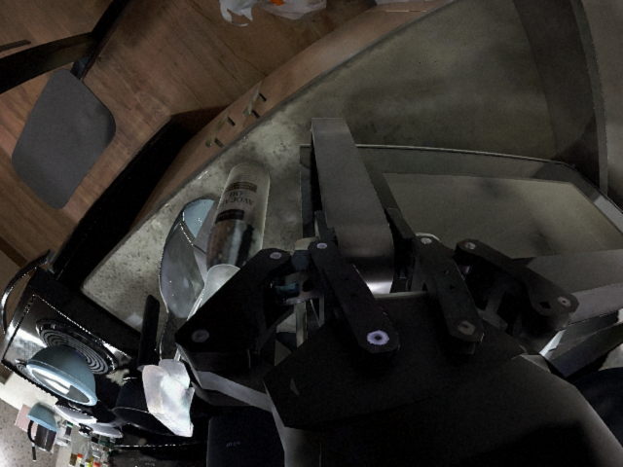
### Give me the direct distance from the slim spray bottle at x=233, y=240 to the spot at pixel x=270, y=380. No need to be exact.
Around 8 inches, point to point.

### From the camera's point of view, is the bowl at x=69, y=365 or the slim spray bottle at x=233, y=240 farther away?
The bowl lies farther out.

### Checking: how far is the light blue round kitchenware at x=78, y=392 from my camera right now? No need to be exact.
I'd say 20 inches.

### Is the spot at pixel x=124, y=377 located more distant from the camera compared to the spot at pixel x=64, y=11? (Y/N)
N

### How far does the camera sit from the spot at pixel x=290, y=371? No need to be exact.
3 inches, roughly.

### distance from camera to the spot at pixel x=538, y=461? No need to be exact.
1 inch or so.

### Is it the spot at pixel x=588, y=433 or the spot at pixel x=270, y=380 that's closer to the camera?
The spot at pixel x=588, y=433, it seems.

